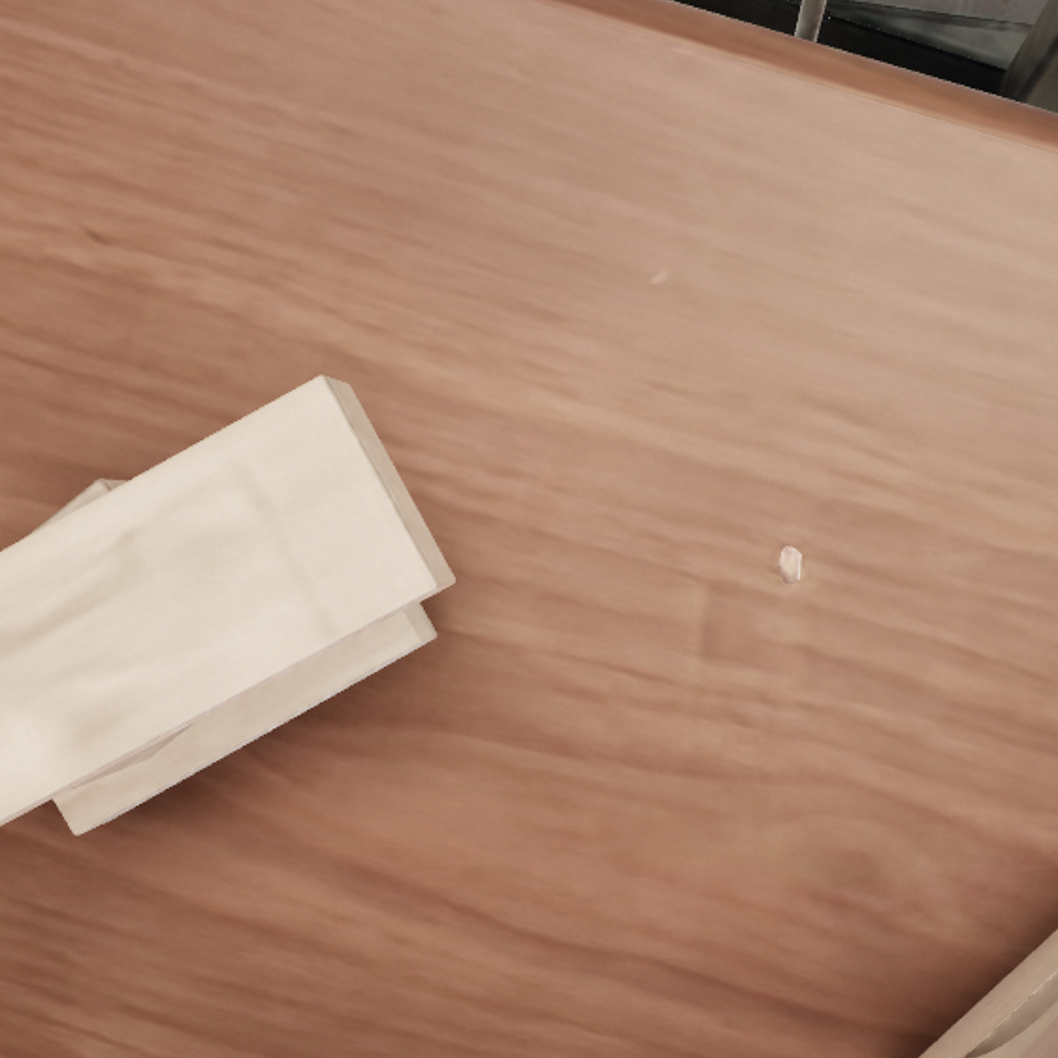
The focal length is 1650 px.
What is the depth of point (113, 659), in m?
0.200
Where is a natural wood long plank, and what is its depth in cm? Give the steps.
Location: (313, 475)
Opposite edges: (103, 495), (217, 709)
Apparent size = √((217 − 103)² + (709 − 495)²) = 242 px
Real size ≈ 2.9 cm
Distance = focal length × real size ÷ apparent size = 1650 × 2.9 ÷ 242 = 19.8 cm
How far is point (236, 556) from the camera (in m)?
0.198
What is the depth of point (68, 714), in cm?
20.0
